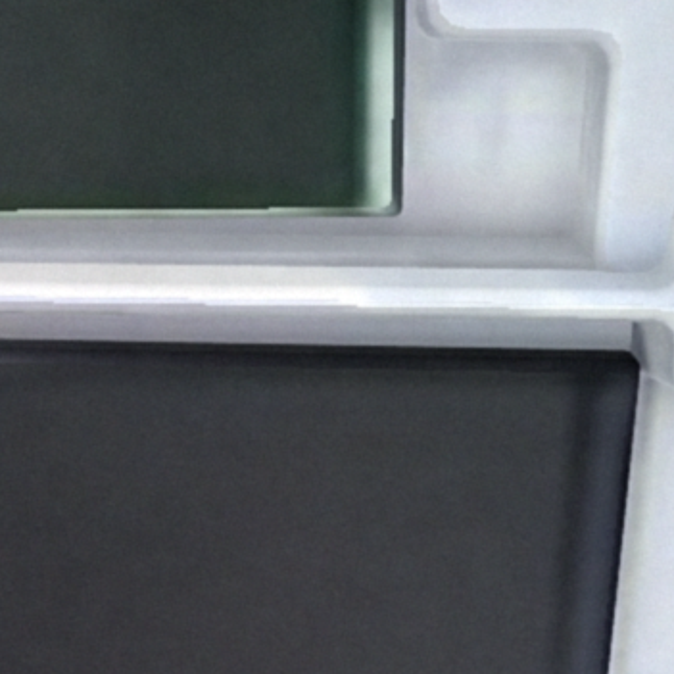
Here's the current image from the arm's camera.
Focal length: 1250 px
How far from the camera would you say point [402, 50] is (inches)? 4.3 inches
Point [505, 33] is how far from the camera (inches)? 4.2 inches
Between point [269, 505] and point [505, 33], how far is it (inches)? 1.9 inches
